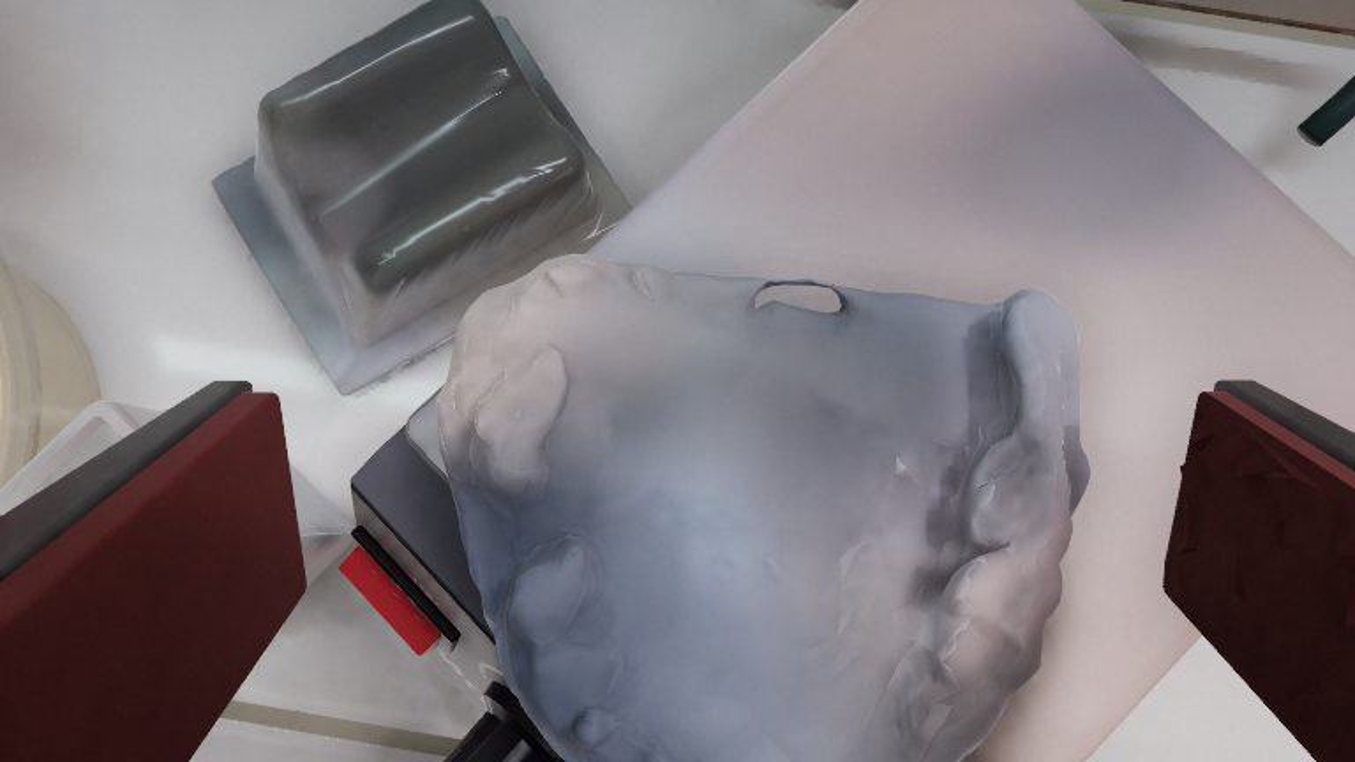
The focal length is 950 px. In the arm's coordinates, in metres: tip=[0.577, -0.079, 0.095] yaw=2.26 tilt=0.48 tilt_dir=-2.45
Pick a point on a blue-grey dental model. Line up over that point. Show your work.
Blue-grey dental model: pixel (819, 508)
Going straight down, the gripper lands at: (724, 496)
Gap right in the image ≈ 0.011 m
Gap up in the image ≈ -0.001 m
Image right, in the arm's axes = (cos(yaw), sin(yaw)) = (cos(2.26), sin(2.26)) = (-0.636, 0.772)
Image up, in the arm's axes = (-sin(yaw), cos(yaw)) = (-0.772, -0.636)
Move = gap right × image right + gap up × image up = 0.011 × (-0.636, 0.772) + (-0.001) × (-0.772, -0.636) = (-0.006, 0.009) m
Target = tip + move = (0.577, -0.079) + (-0.006, 0.009) = (0.571, -0.070) m
Length of the move = √((-0.006)² + 0.009²) = 0.011 m
Already lined up (within 0.02 m)? 0.011 < 0.02, so yes
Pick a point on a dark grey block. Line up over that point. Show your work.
Dark grey block: pixel (433, 124)
Going straight down, the gripper lands at: (724, 496)
Gap right in the image ≈ -0.054 m
Gap up in the image ≈ 0.074 m
Image right, in the arm's axes = (cos(yaw), sin(yaw)) = (cos(2.26), sin(2.26)) = (-0.636, 0.772)
Image up, in the arm's axes = (-sin(yaw), cos(yaw)) = (-0.772, -0.636)
Move = gap right × image right + gap up × image up = -0.054 × (-0.636, 0.772) + 0.074 × (-0.772, -0.636) = (-0.023, -0.089) m
Target = tip + move = (0.577, -0.079) + (-0.023, -0.089) = (0.554, -0.168) m
Length of the move = √((-0.023)² + (-0.089)²) = 0.092 m
Already lined up (within 0.02 m)? 0.092 ≥ 0.02, so no
